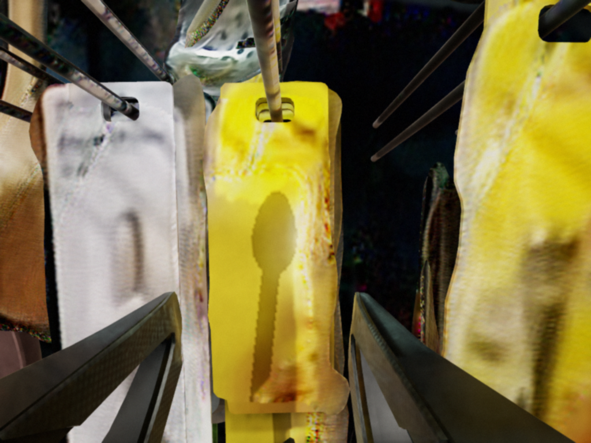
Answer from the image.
Gripper aimed at the point at (301,301), within 1 cm? (Y/N)
N.
where's the point at (430,345) from the tool tip, lateral vertical and depth
Measure in centimetres. No need to be exact.
7 cm to the right, then 5 cm down, then 3 cm forward.
For the point at (195,355), give the up-or-down offset from the gripper's boresight in the wrist image. Measure in centimetres. No need to be exact.
5 cm down.
